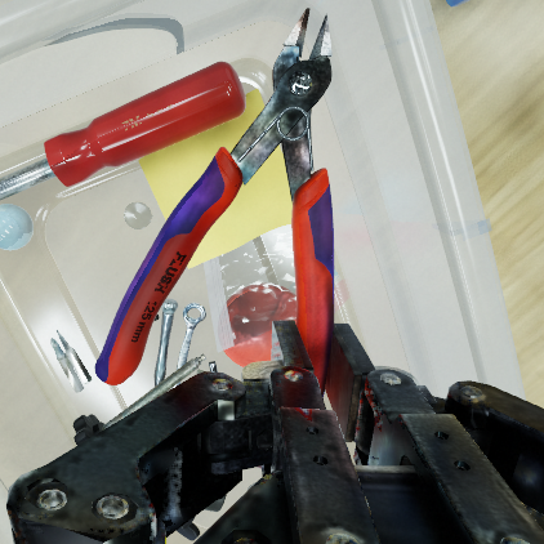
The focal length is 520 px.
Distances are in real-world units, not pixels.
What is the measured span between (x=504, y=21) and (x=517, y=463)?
0.261 metres

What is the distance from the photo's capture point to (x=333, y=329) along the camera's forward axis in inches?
6.46

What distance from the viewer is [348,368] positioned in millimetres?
144

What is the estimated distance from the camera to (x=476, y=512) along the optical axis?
0.082m

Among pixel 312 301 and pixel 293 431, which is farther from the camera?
pixel 312 301

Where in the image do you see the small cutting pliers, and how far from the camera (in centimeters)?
(311,205), 14.8 centimeters

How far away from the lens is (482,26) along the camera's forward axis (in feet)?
0.978

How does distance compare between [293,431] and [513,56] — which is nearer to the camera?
[293,431]

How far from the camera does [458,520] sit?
0.266 ft

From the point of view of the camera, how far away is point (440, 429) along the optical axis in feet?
0.339

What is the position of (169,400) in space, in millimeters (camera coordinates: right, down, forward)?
(-23, 29, 112)

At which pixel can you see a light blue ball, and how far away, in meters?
[0, 226], 0.271 meters

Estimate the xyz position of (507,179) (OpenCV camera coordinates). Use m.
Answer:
(0.138, -0.054, 0.326)

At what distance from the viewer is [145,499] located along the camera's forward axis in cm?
8.1

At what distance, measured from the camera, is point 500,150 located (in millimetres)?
320

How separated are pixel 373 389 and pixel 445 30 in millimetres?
242

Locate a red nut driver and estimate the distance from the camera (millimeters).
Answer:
(152, 112), 257 millimeters

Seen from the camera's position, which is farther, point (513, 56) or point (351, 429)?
point (513, 56)

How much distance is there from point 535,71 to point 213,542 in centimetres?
31.7

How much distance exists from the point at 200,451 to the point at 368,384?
0.044 meters
